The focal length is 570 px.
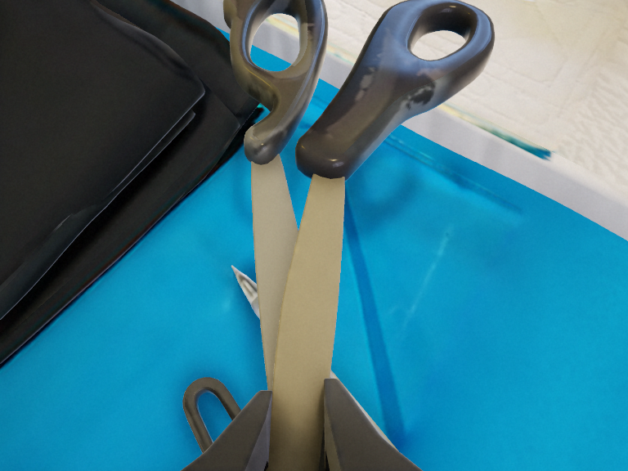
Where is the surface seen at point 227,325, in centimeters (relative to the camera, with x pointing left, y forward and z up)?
(3.8, 24.7, -3.9)

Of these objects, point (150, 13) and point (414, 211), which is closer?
point (414, 211)

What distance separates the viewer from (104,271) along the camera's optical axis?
25.8 centimetres

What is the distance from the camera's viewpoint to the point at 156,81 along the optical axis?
256 mm

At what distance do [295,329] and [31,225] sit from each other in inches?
6.09

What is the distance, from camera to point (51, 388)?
23.4cm

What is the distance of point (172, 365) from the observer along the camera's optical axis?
0.239 meters

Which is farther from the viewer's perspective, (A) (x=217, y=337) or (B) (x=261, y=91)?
(A) (x=217, y=337)

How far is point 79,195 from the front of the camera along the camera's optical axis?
0.237 m

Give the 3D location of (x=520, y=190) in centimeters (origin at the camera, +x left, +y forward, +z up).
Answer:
(-10.2, 28.0, 2.2)

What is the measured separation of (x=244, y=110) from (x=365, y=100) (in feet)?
0.435

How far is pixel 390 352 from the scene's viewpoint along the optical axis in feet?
0.792

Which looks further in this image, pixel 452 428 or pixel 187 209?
pixel 187 209

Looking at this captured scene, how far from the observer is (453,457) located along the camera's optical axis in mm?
222

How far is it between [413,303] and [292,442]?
148 millimetres

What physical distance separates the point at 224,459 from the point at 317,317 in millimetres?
50

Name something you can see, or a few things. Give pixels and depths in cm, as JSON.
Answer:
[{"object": "scissors", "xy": [337, 146], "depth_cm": 15.5}, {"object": "black thread snips", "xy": [207, 383], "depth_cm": 22.7}]

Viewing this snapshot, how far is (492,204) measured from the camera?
0.276 m
